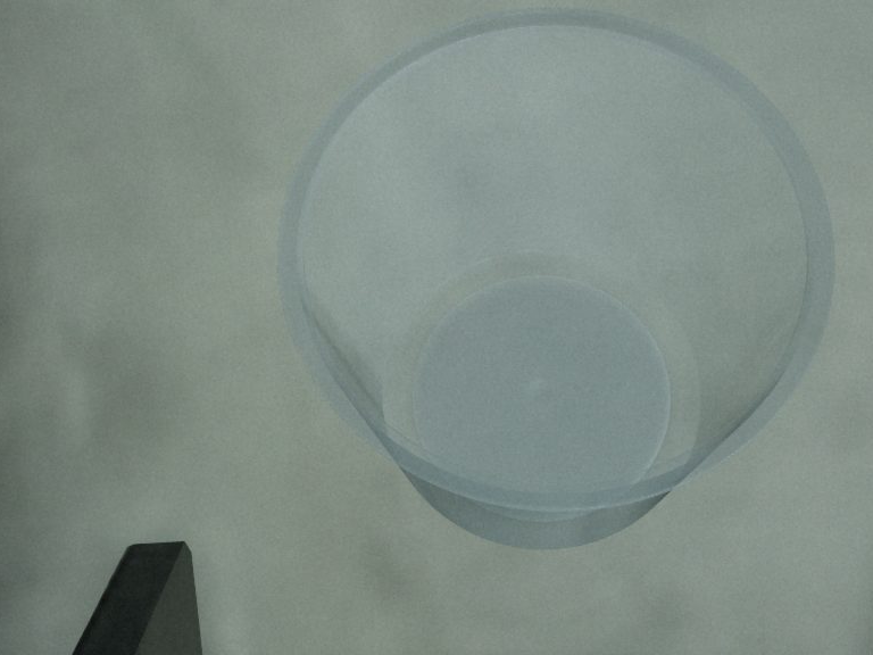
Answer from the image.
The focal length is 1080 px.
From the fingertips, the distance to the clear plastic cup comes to 2.5 inches.
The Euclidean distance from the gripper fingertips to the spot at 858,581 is 2.6 inches.
